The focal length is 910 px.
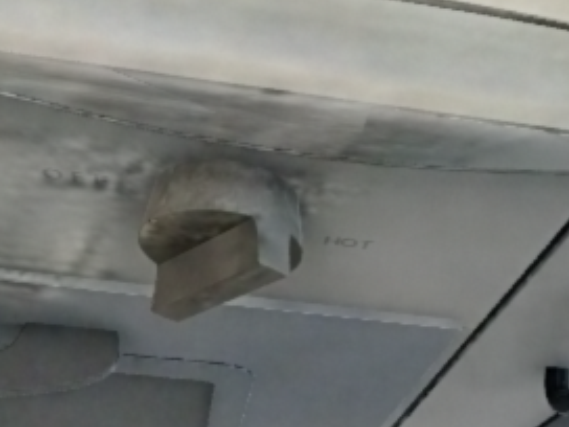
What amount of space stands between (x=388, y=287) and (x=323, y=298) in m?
0.022

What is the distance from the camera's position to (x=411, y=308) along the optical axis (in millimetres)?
281

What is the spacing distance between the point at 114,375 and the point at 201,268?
0.154 meters

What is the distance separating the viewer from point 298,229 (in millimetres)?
218

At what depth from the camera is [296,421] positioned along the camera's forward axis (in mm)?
388

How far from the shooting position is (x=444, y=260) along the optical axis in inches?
9.87

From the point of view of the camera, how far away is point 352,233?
241mm

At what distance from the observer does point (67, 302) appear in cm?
28.6

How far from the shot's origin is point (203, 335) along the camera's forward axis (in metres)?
0.304

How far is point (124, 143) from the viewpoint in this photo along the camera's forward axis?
0.212 metres

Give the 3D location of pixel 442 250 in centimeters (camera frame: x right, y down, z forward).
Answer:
(4.3, 1.0, 24.5)

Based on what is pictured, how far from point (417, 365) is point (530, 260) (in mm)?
83

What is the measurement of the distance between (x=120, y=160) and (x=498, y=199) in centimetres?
9.0

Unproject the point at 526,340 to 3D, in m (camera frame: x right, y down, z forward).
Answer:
(0.081, 0.042, 0.298)
